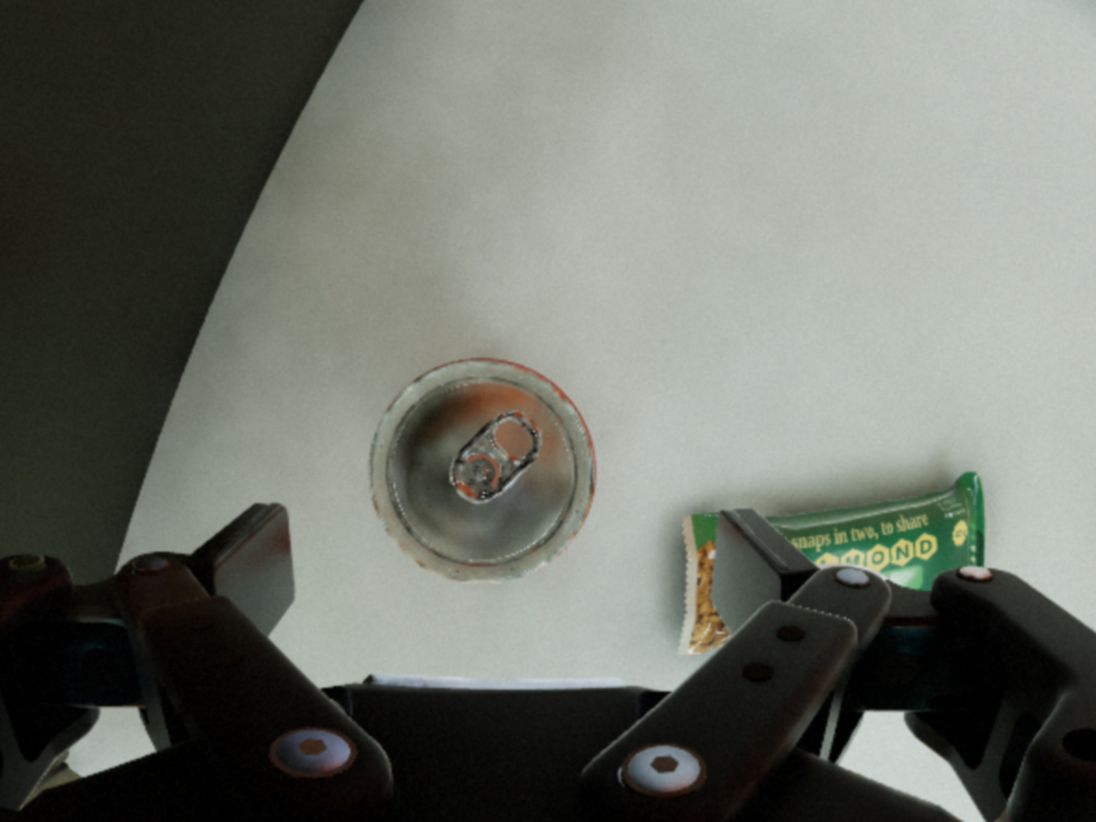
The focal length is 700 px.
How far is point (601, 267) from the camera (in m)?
0.276
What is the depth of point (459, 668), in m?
0.248
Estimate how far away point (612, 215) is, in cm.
27.9
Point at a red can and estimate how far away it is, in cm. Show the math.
Position in the image: (519, 466)
Edges: (369, 470), (596, 470)
Size in pixels = 596 - 369 = 227 px
Physical size: about 5.3 cm
Depth = focal length * physical size / size in pixels = 700 * 5.3 / 227 = 16.3 cm
